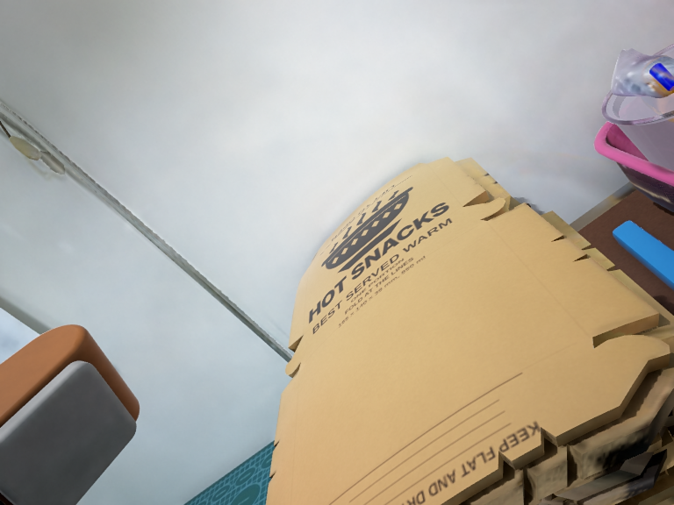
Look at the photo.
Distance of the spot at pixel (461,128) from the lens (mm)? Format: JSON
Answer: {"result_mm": 526}
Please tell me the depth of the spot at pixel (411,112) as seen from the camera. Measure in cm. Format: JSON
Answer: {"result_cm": 51.8}
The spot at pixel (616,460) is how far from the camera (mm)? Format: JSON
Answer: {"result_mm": 181}
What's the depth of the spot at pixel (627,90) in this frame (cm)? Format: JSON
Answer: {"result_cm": 41.7}
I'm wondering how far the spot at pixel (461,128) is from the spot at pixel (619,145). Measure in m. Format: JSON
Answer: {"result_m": 0.151}
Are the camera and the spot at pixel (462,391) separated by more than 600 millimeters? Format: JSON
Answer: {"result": false}
